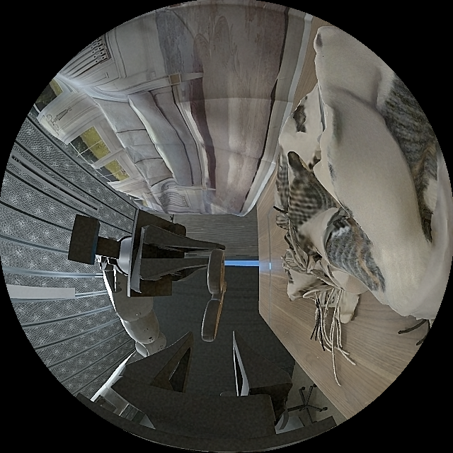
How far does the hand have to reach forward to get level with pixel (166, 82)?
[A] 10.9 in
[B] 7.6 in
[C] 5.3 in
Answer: C
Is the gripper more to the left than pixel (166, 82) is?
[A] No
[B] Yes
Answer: A
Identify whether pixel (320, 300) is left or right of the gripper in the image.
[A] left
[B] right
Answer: B
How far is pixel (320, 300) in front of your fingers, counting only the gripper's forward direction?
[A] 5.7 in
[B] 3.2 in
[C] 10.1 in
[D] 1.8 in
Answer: B
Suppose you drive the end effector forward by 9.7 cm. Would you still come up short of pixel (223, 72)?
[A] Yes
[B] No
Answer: A
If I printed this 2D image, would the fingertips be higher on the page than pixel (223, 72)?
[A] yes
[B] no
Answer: B
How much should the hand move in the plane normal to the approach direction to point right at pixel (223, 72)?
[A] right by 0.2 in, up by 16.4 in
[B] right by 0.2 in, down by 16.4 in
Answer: A
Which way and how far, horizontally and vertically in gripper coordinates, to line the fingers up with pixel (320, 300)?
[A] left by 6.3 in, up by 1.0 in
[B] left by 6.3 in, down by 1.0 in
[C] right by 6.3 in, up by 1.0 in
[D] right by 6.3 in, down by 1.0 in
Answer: D
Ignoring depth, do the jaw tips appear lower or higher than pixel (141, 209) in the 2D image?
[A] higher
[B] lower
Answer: B
